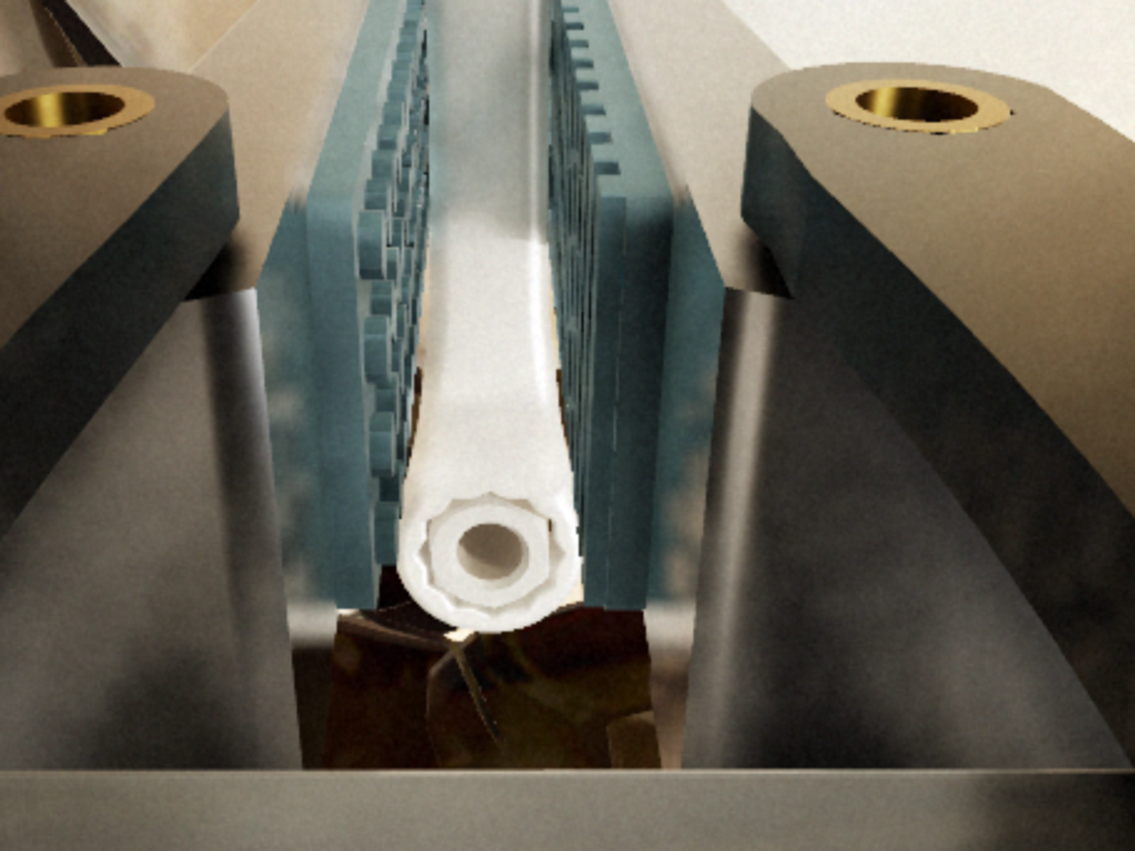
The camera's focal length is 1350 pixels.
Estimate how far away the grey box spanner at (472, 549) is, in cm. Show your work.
True span ≈ 1.2 cm
Edges: (429, 549), (548, 549)
Apparent span = 548 − 429 = 119 px
Distance = focal length × true span / apparent span = 1350 × 1.2 / 119 = 13.6 cm
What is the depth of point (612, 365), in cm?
6.1
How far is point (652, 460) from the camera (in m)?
0.06
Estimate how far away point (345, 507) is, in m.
0.06
